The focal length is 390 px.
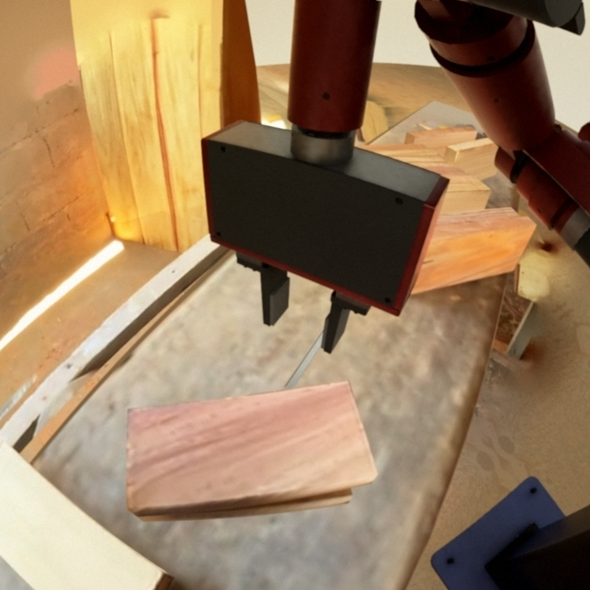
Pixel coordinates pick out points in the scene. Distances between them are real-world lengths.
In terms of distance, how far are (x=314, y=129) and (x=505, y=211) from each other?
0.34m

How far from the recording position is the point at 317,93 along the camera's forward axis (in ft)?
0.58

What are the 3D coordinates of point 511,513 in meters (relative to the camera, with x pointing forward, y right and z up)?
(0.820, 0.584, -0.578)

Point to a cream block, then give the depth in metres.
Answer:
(82, 561), 0.199 metres

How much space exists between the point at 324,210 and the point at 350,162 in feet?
0.10

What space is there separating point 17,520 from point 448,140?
0.78m

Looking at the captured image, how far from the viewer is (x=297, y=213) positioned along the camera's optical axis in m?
0.23

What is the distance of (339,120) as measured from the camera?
18.8cm

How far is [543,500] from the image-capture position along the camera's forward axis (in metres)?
0.84

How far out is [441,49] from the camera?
16.7cm

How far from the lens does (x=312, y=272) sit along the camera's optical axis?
25.6cm

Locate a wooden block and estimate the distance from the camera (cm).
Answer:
[452, 216], 40.5 cm

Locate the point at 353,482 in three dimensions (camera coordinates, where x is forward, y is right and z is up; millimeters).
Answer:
(242, 39, -127)

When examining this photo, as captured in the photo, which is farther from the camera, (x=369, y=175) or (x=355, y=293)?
(x=355, y=293)

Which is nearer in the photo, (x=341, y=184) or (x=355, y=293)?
(x=341, y=184)

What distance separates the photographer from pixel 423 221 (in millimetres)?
192

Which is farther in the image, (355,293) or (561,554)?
(561,554)

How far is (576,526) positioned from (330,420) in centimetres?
68.3

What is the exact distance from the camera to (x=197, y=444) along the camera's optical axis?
25.0 cm
